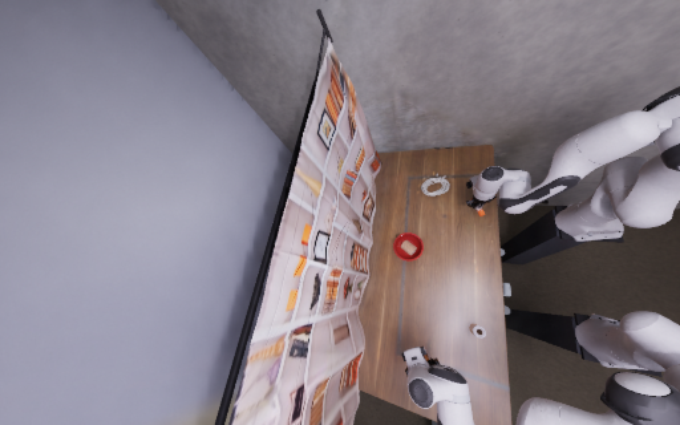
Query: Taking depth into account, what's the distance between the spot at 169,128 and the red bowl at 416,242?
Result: Roughly 145.0cm
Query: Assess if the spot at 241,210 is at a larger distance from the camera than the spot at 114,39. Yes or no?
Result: Yes
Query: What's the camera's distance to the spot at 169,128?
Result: Roughly 102.4cm
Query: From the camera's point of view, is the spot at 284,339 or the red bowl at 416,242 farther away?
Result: The red bowl at 416,242
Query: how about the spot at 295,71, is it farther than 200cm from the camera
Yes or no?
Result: No
